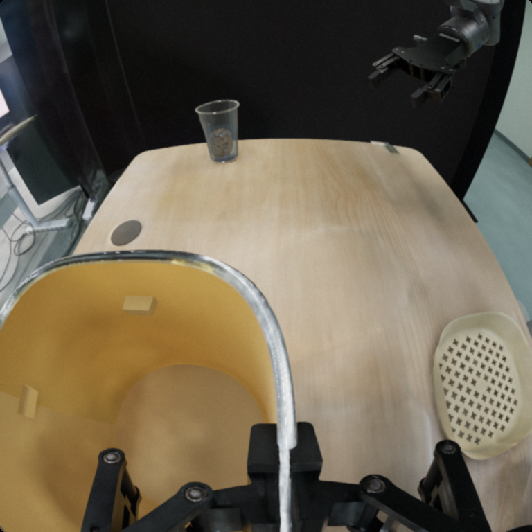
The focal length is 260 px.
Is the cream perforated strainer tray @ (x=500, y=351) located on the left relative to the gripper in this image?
no
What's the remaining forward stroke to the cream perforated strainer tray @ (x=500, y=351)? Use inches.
Approx. 4.4 inches.
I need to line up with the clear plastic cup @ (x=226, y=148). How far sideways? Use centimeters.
Something like 6.8 centimeters left.
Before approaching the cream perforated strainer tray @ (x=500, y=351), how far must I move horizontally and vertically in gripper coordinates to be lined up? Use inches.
It's 9.5 inches right and 1.6 inches down.
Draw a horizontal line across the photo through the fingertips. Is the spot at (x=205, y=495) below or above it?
The spot at (x=205, y=495) appears below the fingertips in the photo.
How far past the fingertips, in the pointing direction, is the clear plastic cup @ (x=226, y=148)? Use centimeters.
Something like 32.1 centimeters.
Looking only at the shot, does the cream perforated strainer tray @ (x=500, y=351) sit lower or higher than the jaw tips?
The cream perforated strainer tray @ (x=500, y=351) is higher in the shot.
